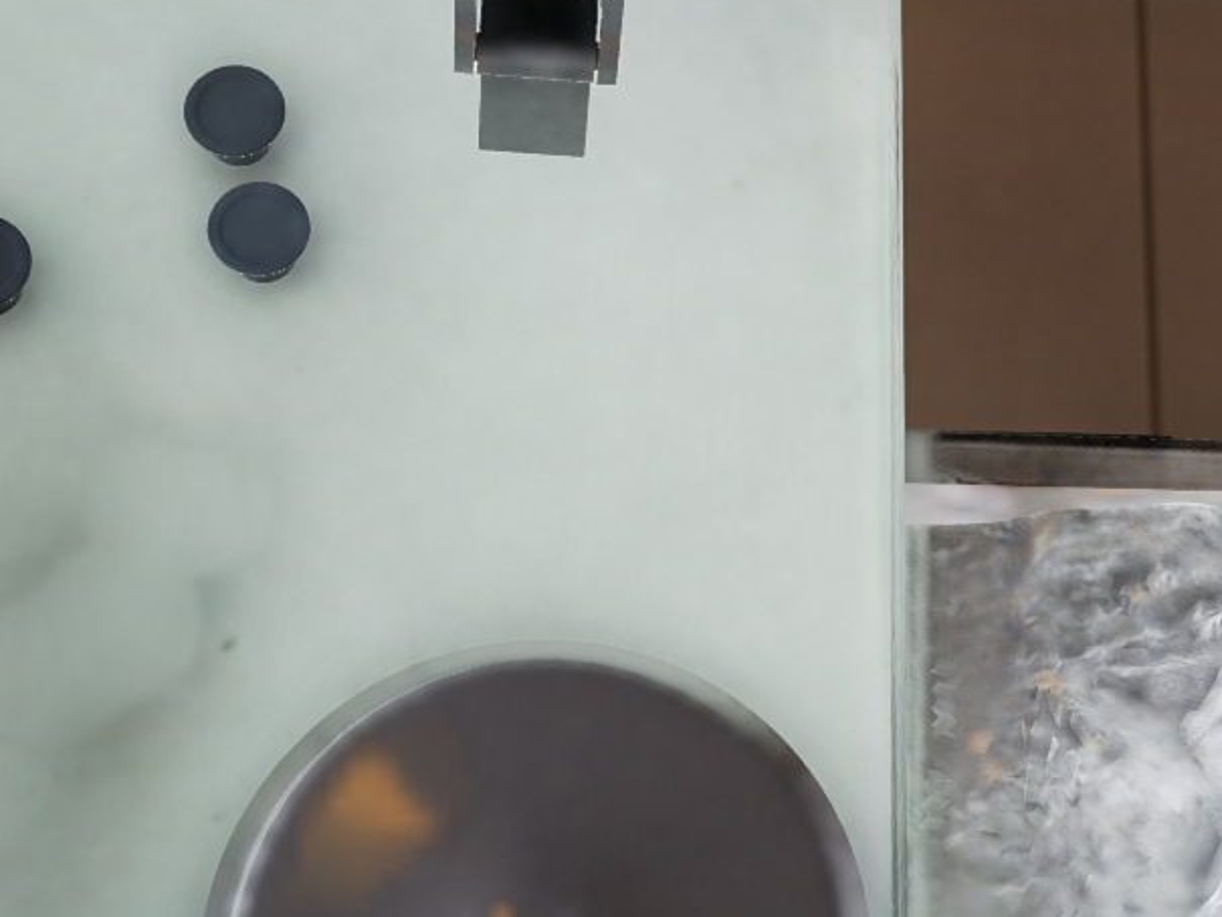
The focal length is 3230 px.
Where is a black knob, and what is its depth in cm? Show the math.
Pixel: (249, 126)
Edges: (194, 84), (276, 139)
Size in the image = √((276 − 194)² + (139 − 84)²) = 99 px
Actual size ≈ 2.5 cm
Distance from the camera = focal length × actual size ÷ size in the image = 3230 × 2.5 ÷ 99 = 81.6 cm
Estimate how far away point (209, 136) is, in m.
0.797
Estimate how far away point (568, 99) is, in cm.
70.2
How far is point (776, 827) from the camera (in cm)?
73.2
